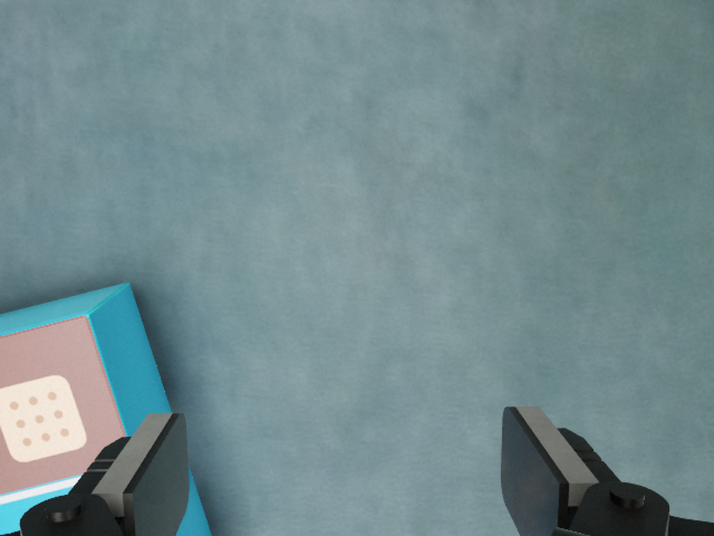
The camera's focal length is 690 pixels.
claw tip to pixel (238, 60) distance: 18.4 centimeters.
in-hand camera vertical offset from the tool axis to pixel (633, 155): Up by 6.1 centimeters.
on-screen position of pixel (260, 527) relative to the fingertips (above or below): Below.
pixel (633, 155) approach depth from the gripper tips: 15.1 centimeters.
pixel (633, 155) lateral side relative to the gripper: Right.
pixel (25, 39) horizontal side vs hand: Left.
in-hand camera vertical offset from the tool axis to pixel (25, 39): Up by 10.6 centimeters.
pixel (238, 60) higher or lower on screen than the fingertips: Higher.
